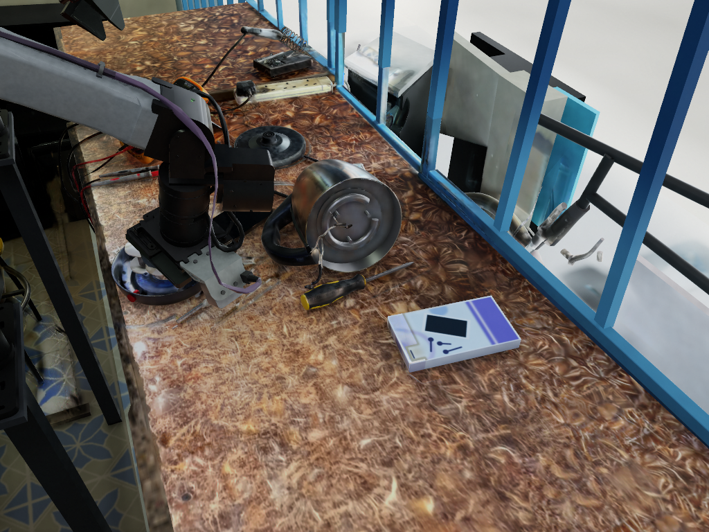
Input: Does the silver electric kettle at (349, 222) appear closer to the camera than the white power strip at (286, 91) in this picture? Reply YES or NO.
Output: YES
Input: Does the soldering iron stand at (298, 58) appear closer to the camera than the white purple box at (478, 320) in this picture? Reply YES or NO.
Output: NO
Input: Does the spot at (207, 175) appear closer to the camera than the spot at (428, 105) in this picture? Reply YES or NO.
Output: YES
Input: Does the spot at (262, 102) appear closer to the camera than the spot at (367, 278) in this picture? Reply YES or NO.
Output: NO
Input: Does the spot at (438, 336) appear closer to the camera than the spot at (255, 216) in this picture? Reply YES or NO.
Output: YES
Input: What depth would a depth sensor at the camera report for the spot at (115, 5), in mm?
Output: Seen from the camera, the spot at (115, 5) lies at a depth of 1022 mm.
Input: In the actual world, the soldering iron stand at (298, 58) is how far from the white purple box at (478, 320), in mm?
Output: The real-world distance between the soldering iron stand at (298, 58) and the white purple box at (478, 320) is approximately 910 mm.
